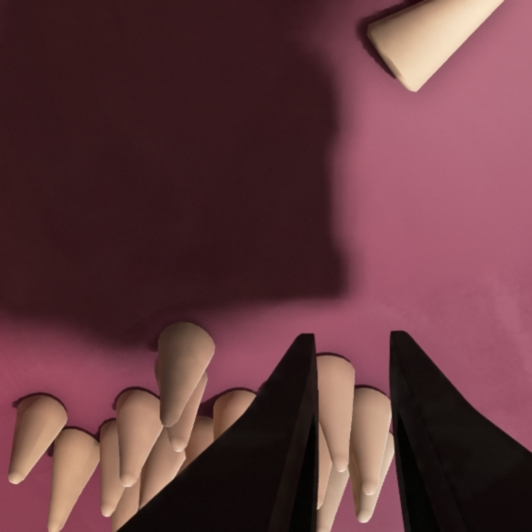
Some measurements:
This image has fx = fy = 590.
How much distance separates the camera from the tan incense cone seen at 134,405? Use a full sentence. The picture puts the tan incense cone seen at 134,405 at a depth of 8.4in.
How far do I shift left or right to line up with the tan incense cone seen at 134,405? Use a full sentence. With respect to the gripper tips, the lateral displacement of the tan incense cone seen at 134,405 is 2.9in to the left.
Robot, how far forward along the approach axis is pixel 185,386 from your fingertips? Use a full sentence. The remaining forward travel before the fingers are even with pixel 185,386 is 1.8in.
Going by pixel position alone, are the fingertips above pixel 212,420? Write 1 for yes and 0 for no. 1.
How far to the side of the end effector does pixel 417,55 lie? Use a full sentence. The side-to-side move that centers the gripper on pixel 417,55 is 0.6in to the right.
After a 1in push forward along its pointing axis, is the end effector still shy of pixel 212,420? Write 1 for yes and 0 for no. 1
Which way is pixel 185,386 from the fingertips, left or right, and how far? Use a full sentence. Relative to the jaws, the side-to-side position of pixel 185,386 is 1.9in to the left.
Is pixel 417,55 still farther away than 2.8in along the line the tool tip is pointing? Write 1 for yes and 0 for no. 0
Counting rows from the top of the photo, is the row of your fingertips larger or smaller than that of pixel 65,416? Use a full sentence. The row number is smaller for the fingertips.
